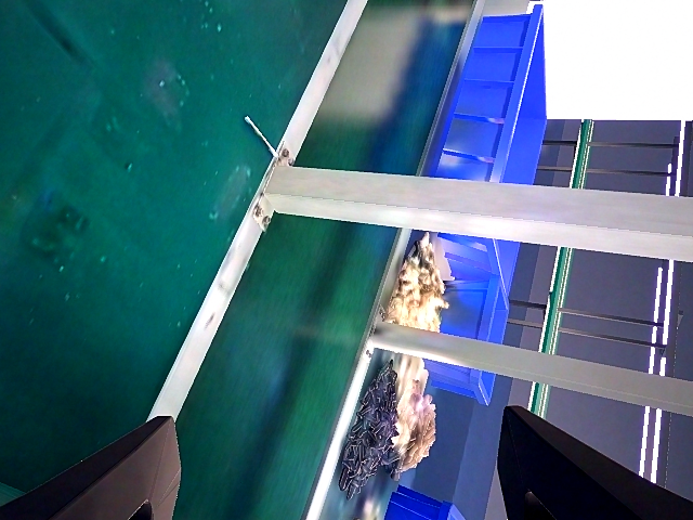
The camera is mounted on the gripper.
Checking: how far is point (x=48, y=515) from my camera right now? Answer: I'd estimate 2.4 inches.
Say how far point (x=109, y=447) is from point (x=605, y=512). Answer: Just about 2.6 inches.
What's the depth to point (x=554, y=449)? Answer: About 2.9 inches from the camera.
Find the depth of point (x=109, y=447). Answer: It's roughly 3.2 inches from the lens.
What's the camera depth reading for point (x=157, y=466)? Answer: Approximately 3.6 inches.
